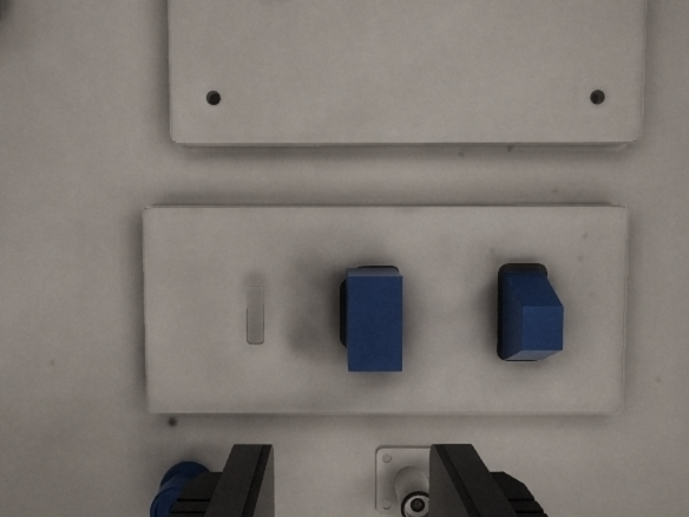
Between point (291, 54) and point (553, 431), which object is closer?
point (291, 54)

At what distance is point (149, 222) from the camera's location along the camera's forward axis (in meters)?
0.164

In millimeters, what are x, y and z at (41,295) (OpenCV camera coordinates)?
(-77, 9, 174)

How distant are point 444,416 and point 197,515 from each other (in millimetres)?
91

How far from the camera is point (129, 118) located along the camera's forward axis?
0.170m

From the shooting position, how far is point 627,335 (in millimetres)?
179

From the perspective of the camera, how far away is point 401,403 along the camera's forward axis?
17.0 centimetres

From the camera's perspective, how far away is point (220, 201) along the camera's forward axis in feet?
0.567

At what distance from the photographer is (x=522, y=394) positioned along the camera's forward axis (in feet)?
0.561

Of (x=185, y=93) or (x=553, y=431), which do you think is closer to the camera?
(x=185, y=93)

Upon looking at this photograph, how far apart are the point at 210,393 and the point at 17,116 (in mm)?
84

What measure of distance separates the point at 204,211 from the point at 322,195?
3.0cm

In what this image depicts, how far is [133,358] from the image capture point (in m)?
0.176

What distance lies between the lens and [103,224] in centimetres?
17.3

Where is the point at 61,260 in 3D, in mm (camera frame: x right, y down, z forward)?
(-71, 0, 173)

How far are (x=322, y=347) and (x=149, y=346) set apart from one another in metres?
0.042
